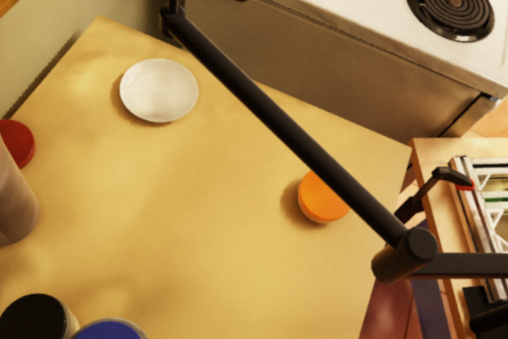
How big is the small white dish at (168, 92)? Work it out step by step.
True size ≈ 10.9 cm
Edges: (119, 90), (198, 90)
Apparent size = 198 - 119 = 79 px
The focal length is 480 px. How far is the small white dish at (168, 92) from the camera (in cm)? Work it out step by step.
Distance from the camera = focal length × true size / apparent size = 480 × 10.9 / 79 = 66.2 cm
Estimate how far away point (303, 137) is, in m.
0.427
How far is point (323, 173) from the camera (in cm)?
42.2
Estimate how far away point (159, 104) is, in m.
0.692
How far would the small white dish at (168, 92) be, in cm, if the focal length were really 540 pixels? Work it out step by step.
Distance from the camera = focal length × true size / apparent size = 540 × 10.9 / 79 = 74.5 cm
